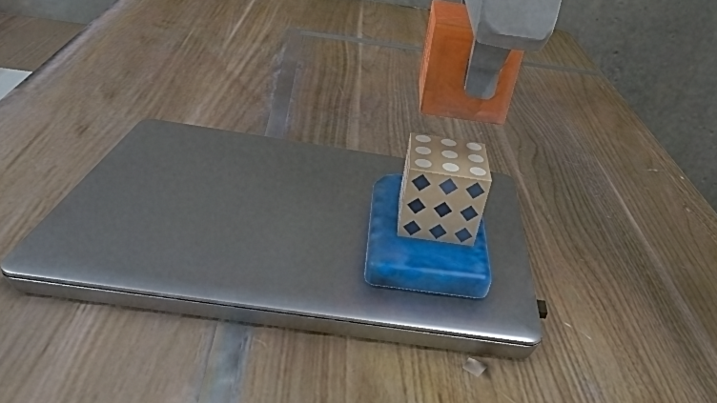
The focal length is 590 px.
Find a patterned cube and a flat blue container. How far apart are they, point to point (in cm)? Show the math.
Patterned cube: pixel (461, 181), depth: about 39.7 cm
Flat blue container: pixel (464, 270), depth: about 40.8 cm
Gap in the image plane: about 6.0 cm
Depth gap = 40.8 - 39.7 = 1.1 cm
Total distance = sqrt(gap in the image plane^2 + depth gap^2) = sqrt(6.0^2 + 1.1^2) = 6.1 cm
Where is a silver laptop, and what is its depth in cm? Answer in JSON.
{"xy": [297, 228], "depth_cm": 45.1}
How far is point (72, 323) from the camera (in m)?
0.37
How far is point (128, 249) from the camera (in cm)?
40.1
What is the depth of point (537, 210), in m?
0.58
